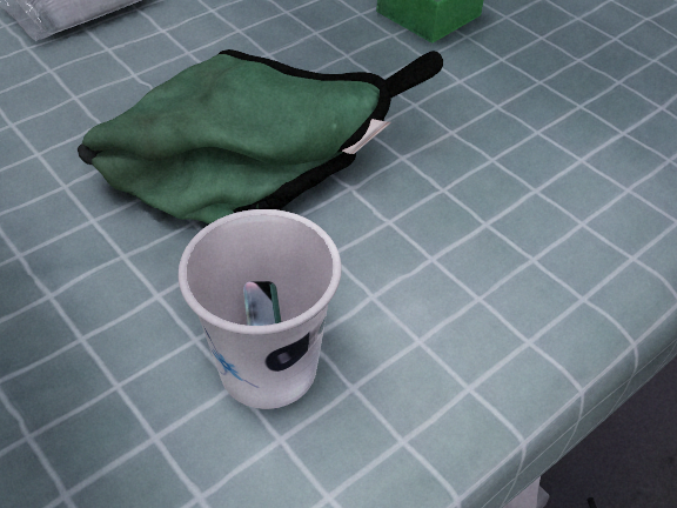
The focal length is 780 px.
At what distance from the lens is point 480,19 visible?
65.3cm

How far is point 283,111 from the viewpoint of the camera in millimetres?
482

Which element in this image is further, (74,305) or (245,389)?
(74,305)

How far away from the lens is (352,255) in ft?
1.55

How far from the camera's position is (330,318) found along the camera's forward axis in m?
0.44

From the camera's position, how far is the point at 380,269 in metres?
0.47

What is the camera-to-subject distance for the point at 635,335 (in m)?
0.44

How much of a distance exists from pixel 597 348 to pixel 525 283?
0.06 meters

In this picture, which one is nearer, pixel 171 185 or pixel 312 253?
pixel 312 253

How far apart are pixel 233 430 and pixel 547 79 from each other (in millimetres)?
373

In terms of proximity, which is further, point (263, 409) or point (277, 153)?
point (277, 153)

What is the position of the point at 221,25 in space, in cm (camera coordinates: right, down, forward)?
(-9.6, -18.7, 63.7)

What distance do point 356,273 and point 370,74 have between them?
0.13 m

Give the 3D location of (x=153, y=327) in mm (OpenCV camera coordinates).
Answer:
(-104, 41, 436)

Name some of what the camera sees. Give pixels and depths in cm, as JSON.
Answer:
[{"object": "crumpled green towel", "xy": [208, 155], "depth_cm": 48.9}]

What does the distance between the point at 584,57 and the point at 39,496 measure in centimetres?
50.2

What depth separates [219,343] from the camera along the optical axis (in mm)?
358

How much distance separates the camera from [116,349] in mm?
425
